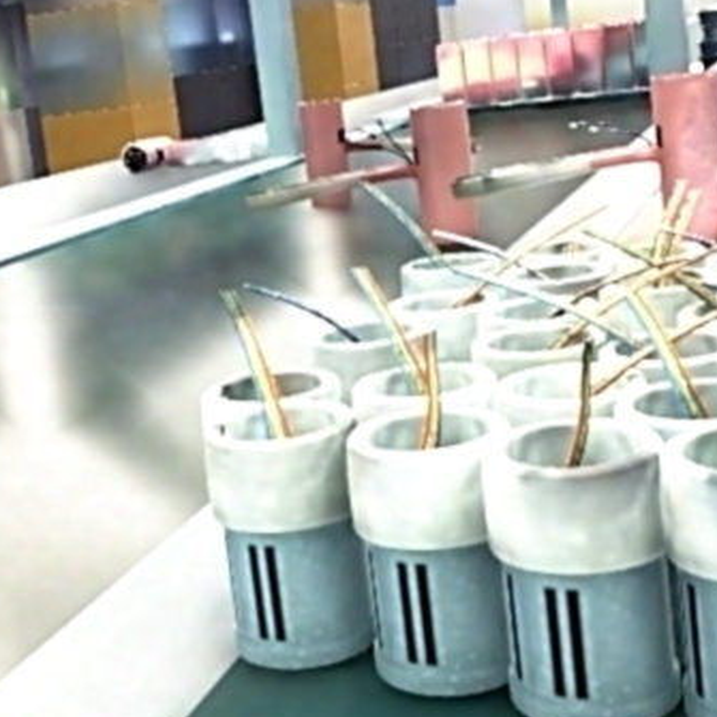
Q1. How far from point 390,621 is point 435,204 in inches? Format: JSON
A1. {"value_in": 24.7}

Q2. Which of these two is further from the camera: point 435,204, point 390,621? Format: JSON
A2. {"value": "point 435,204"}

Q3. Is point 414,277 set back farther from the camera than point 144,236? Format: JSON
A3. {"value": false}

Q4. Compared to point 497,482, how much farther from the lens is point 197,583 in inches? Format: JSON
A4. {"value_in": 3.8}

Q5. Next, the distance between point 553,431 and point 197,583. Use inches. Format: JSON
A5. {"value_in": 4.8}

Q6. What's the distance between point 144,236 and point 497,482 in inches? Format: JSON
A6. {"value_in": 35.6}

